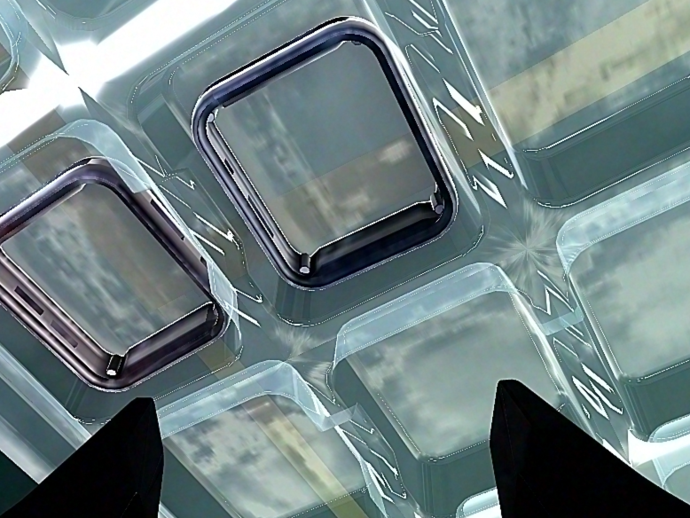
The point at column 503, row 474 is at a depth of 4 inches.
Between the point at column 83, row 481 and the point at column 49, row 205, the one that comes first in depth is the point at column 83, row 481.
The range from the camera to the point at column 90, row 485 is 3 inches.
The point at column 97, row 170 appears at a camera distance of 6 inches.
